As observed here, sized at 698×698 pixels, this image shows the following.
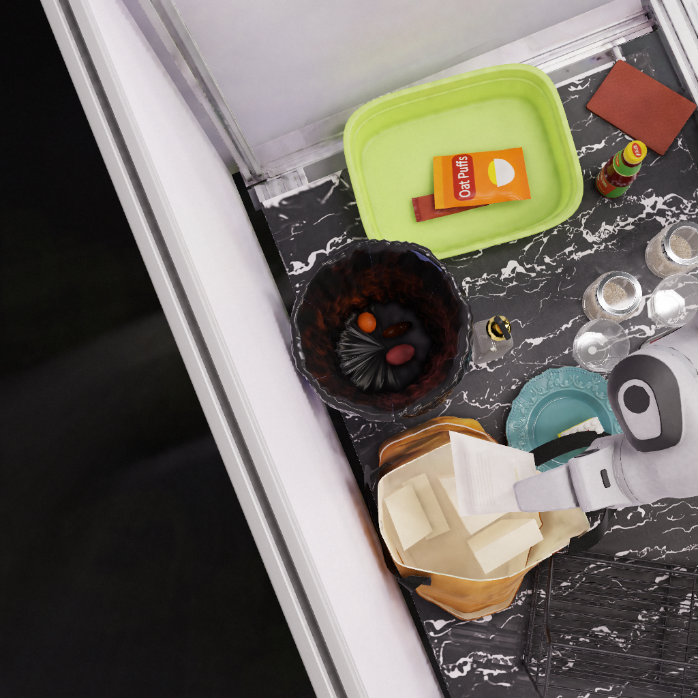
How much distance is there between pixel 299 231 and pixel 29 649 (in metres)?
1.354

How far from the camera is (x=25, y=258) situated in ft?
8.187

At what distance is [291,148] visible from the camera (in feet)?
5.674

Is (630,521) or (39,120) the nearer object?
(630,521)

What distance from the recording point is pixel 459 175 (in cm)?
164.5

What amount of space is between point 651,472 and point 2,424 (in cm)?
178.6

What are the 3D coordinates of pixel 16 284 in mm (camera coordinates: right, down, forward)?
(-834, -161, 2490)

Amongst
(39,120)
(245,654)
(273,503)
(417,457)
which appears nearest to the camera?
(273,503)

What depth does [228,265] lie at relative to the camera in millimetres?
1086

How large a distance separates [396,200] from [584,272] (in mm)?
336

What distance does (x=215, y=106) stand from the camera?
1392 millimetres

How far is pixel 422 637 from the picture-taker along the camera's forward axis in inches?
92.36

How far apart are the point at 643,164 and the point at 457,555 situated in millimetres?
717

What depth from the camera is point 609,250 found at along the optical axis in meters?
1.650

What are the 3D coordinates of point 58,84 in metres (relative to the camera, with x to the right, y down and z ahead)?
(-0.739, -0.675, 2.536)

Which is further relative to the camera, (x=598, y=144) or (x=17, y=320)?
(x=17, y=320)

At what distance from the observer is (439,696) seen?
158.8 cm

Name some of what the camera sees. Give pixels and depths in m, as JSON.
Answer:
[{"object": "bin", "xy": [328, 278], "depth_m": 1.425}, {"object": "orange packet", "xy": [506, 177], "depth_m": 1.635}, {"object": "white packet", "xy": [496, 472], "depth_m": 1.296}, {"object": "clear glass cup", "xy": [596, 336], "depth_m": 1.628}, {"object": "black wire dish rack", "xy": [549, 659], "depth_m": 1.351}, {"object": "reddish-brown rectangular slab", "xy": [662, 120], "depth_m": 1.659}]
